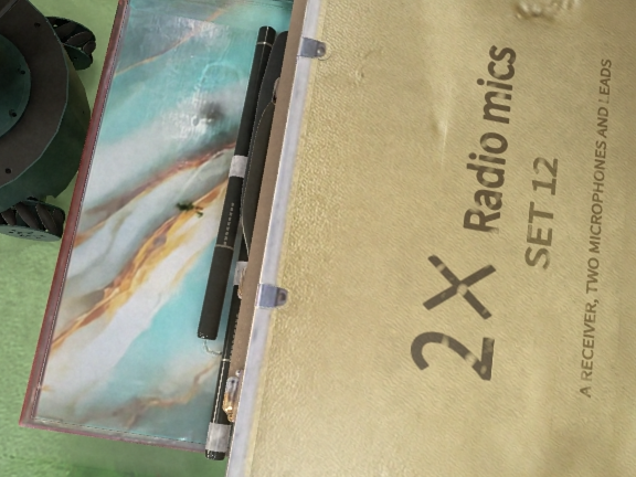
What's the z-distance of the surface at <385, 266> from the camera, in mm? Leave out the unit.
515
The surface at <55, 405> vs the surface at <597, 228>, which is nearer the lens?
surface at <597, 228>
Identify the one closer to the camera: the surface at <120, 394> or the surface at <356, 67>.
surface at <356, 67>
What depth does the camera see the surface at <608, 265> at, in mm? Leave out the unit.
537
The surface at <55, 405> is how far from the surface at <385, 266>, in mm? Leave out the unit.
403
